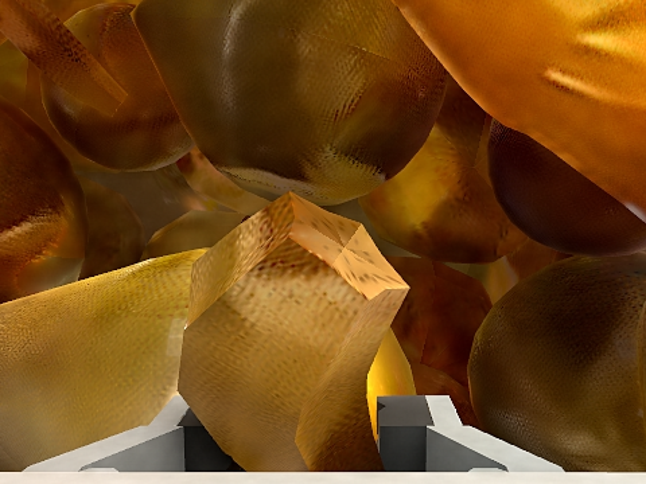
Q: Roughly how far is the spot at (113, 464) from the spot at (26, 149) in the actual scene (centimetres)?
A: Around 19.0 cm.
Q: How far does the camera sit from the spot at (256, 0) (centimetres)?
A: Around 17.4 cm.
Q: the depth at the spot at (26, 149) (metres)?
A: Around 0.240 m.
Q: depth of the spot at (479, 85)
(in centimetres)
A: Around 14.5 cm.
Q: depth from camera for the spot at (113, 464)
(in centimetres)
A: Around 8.8 cm.
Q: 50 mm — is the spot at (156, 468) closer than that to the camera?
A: No.
